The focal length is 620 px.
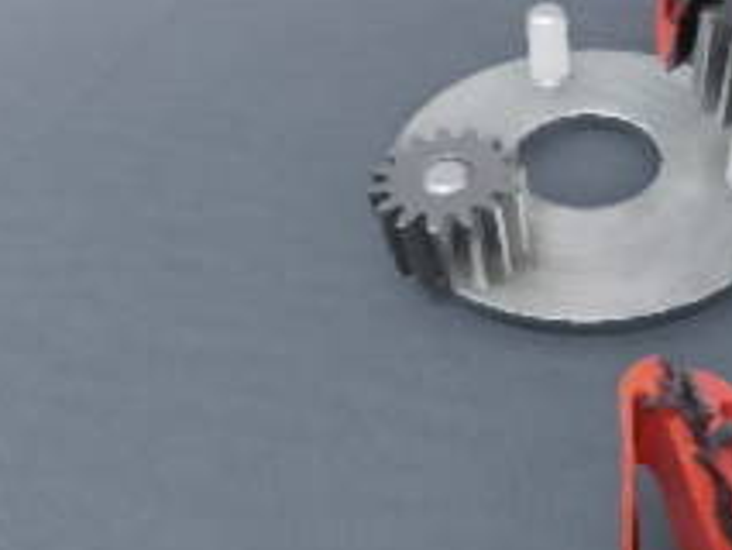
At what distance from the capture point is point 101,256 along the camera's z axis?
0.238 meters

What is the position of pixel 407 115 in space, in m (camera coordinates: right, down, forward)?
(0.020, -0.063, 0.252)

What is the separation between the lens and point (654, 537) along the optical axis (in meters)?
0.124

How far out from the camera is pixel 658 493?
0.424 feet

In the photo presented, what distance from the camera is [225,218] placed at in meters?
0.236

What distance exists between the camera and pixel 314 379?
18.0 centimetres

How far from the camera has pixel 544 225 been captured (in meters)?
0.183

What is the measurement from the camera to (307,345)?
188mm

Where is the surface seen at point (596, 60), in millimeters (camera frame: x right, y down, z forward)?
(92, -86, 233)

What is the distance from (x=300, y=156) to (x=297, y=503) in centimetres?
13.4

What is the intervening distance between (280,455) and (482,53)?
18.8 centimetres

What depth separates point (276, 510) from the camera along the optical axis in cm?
15.8

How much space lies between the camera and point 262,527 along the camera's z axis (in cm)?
15.6

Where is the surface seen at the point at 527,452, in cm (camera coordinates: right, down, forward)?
(4.0, 4.3, 14.6)

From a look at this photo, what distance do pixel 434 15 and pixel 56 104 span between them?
16.4 cm
